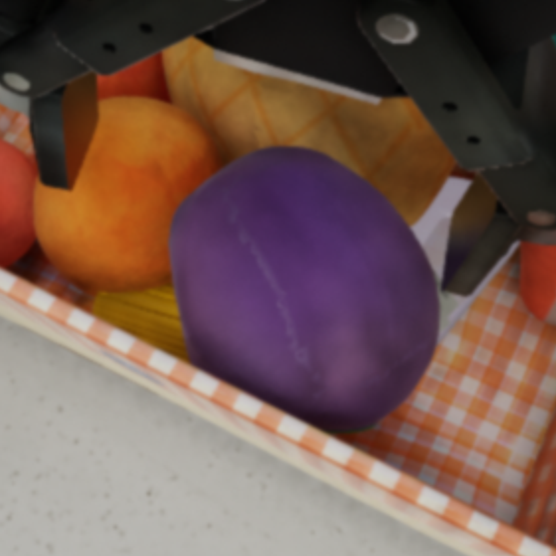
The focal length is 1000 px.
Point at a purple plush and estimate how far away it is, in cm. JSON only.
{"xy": [276, 278], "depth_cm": 22.1}
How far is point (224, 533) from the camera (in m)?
0.300
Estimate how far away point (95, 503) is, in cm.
30.4
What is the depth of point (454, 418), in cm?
31.1
